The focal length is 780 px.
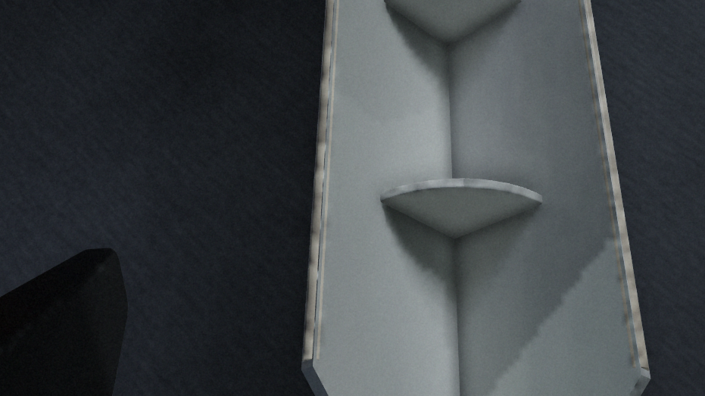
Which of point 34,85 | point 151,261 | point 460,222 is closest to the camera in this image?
point 460,222

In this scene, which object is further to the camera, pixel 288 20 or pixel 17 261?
pixel 288 20

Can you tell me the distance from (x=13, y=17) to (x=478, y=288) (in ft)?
0.522

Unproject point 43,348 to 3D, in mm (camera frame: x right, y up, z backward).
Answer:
(-33, -16, -83)

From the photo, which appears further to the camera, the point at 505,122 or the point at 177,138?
the point at 177,138

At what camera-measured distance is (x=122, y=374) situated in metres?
0.165

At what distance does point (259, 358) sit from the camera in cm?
16.6

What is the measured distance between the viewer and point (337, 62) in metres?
0.129

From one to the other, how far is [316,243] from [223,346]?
0.066m

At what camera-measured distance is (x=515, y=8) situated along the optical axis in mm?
145

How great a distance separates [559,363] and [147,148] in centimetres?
12.1

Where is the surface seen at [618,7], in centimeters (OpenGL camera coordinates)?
(7.2, 5.1, -21.1)

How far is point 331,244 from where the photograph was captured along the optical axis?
11.3cm

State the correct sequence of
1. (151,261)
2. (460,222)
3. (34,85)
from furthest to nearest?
(34,85), (151,261), (460,222)

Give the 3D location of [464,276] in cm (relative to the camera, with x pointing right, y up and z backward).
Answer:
(1.9, -1.3, -13.0)

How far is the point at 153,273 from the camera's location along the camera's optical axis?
0.176 metres

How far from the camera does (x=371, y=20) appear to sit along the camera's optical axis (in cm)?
14.0

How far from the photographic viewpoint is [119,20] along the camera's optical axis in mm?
213

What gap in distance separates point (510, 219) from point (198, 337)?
0.254 feet

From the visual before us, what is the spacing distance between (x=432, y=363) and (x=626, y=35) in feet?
0.411

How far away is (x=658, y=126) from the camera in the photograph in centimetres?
19.2

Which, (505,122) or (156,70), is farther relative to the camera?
(156,70)
